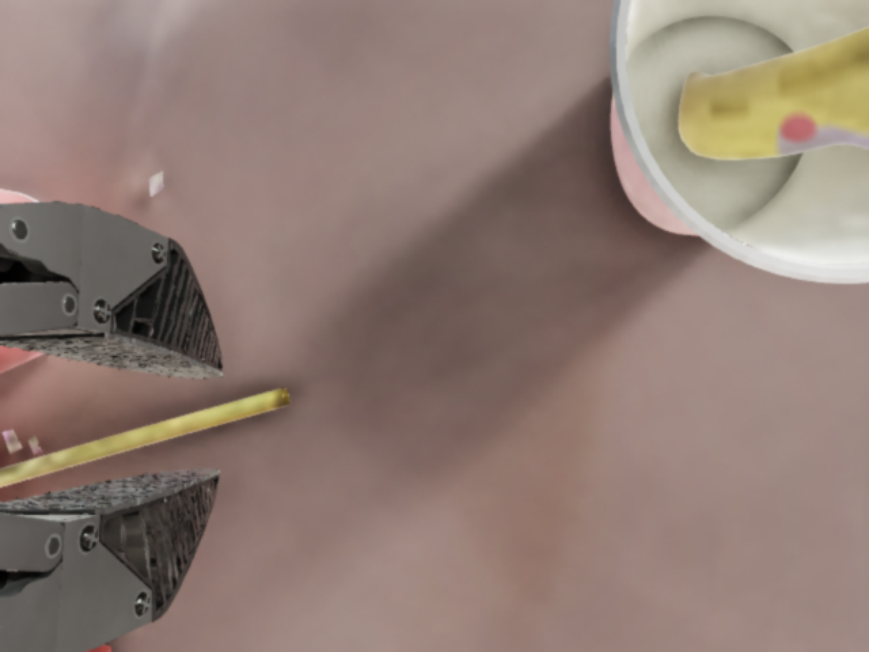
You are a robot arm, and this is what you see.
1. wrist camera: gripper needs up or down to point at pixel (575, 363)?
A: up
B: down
A
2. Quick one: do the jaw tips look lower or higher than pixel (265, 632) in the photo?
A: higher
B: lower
A
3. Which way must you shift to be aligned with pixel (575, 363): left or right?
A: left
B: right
B
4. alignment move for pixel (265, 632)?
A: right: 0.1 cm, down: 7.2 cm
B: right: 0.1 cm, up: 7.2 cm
A
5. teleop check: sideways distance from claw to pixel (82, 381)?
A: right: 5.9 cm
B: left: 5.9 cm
B
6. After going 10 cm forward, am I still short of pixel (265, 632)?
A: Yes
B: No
B
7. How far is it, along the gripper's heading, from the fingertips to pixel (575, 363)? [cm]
1.8 cm
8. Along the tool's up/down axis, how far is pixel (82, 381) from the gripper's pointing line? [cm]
up: 1.4 cm
